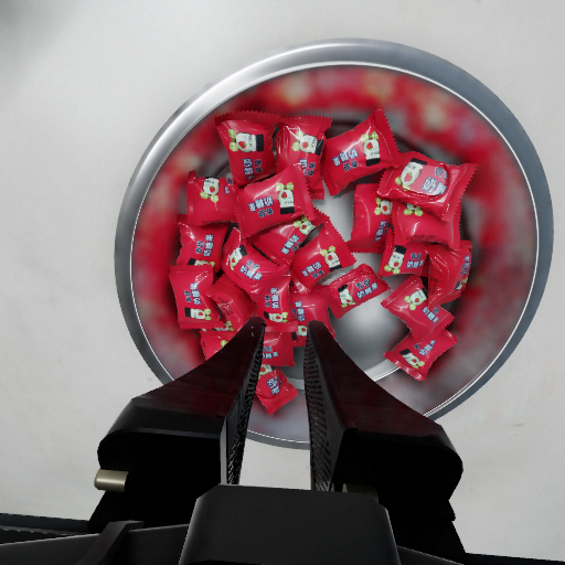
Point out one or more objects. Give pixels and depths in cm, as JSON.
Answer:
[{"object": "red candy", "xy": [199, 309], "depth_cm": 16.9}]

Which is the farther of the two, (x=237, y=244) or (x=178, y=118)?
(x=237, y=244)

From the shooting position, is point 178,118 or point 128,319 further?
point 128,319

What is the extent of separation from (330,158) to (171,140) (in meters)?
0.080

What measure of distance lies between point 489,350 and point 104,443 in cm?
20.0

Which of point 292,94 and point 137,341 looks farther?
point 137,341

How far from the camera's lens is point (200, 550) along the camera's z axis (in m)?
0.025

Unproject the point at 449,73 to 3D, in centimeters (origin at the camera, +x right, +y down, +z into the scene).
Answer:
(6.9, -8.6, 11.3)

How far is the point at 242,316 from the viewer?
168mm

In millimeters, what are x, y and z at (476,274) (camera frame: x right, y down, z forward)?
(122, -5, 174)

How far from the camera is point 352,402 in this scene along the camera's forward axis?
6.6 centimetres

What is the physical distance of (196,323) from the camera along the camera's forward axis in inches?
7.05

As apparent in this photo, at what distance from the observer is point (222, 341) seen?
18.6 centimetres

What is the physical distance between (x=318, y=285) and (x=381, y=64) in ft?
0.374

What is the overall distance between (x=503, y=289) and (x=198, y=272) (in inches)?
7.11

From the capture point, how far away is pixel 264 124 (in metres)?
0.129

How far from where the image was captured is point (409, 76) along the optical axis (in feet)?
0.375

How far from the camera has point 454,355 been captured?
0.609 feet
